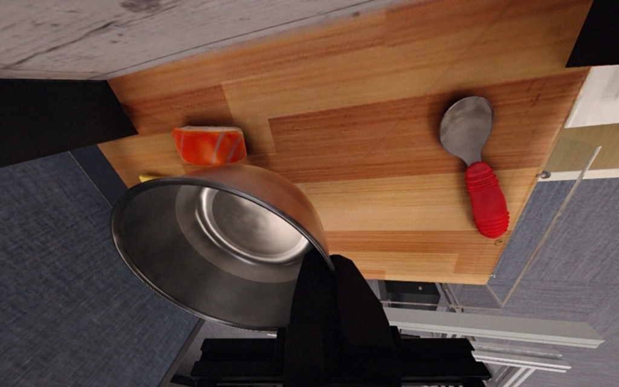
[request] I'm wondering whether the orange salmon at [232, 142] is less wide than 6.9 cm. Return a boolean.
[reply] True
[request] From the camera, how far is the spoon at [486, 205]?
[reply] That's 14 cm.
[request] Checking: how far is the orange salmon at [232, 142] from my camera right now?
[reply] Looks like 14 cm.
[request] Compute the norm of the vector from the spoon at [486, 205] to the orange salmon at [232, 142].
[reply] About 20 cm apart.
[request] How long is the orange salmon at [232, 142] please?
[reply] close to 5 cm
